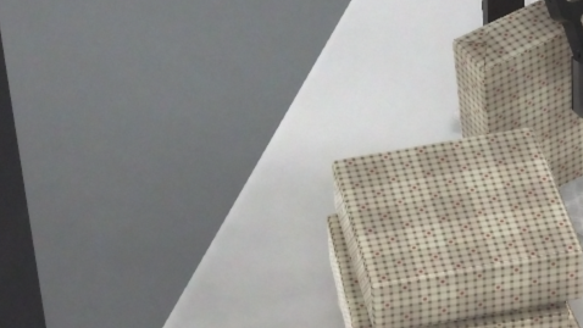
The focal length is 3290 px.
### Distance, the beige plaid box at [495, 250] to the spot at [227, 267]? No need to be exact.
Around 0.2 m.

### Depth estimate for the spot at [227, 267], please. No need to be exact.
Around 1.7 m.

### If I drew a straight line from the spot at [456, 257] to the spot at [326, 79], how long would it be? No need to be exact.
Around 0.3 m.

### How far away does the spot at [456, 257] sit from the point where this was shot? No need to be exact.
Around 1.6 m.

